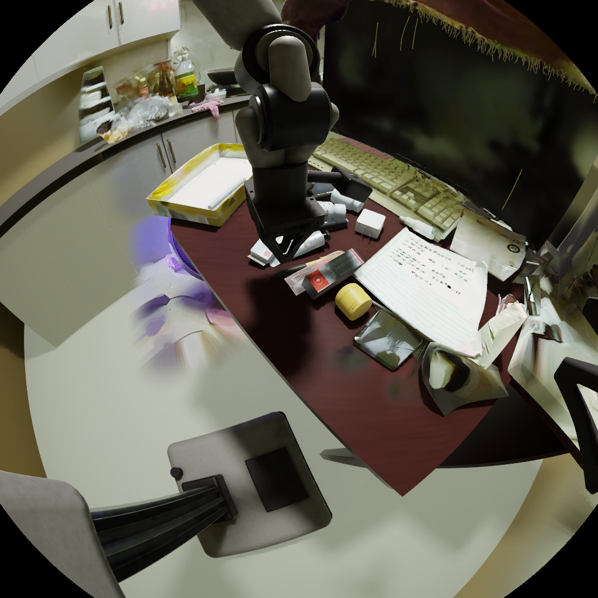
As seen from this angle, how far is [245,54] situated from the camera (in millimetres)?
119

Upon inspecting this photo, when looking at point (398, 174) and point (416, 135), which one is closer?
point (416, 135)

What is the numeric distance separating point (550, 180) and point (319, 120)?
18.31 inches

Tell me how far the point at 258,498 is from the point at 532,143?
3.769 feet

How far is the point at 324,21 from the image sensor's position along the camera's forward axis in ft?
1.057

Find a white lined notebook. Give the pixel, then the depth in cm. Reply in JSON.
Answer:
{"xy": [444, 294], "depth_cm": 33.7}

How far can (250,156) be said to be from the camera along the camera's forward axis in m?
0.195

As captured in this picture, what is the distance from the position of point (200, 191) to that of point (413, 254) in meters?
0.471

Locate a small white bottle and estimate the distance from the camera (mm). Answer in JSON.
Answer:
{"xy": [428, 234], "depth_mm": 413}

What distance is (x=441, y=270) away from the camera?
0.365m

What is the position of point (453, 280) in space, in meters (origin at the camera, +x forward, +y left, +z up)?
(0.345, -0.246, 0.029)

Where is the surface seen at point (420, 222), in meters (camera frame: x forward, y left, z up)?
(0.420, -0.230, 0.146)

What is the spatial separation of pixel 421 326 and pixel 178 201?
0.534 meters

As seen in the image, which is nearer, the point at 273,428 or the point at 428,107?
the point at 428,107

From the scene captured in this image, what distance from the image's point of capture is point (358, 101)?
1.596 ft

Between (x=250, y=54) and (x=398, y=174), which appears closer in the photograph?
(x=250, y=54)

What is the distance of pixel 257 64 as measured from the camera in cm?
12.7

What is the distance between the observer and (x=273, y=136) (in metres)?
0.151

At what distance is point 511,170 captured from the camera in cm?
31.0
